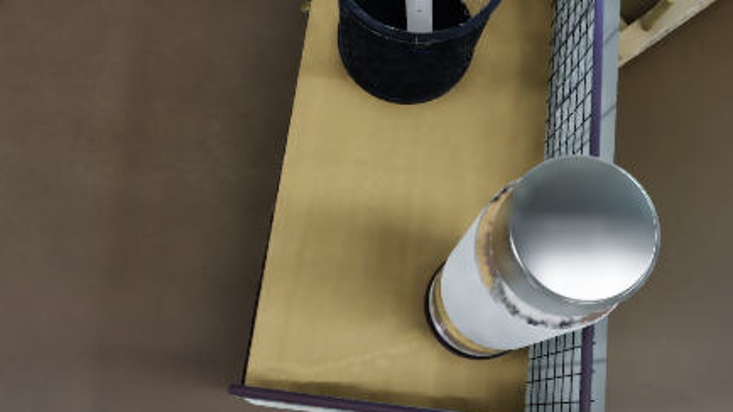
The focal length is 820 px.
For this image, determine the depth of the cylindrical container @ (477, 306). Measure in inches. 12.5 inches.
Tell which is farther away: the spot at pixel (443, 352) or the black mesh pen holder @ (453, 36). The spot at pixel (443, 352).
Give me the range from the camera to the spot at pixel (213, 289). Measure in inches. 24.1 inches.
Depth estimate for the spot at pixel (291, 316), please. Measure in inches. 17.9 inches.
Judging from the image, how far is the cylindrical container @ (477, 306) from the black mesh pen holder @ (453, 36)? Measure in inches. 5.5 inches.
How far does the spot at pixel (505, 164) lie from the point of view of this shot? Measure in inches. 18.9 inches.
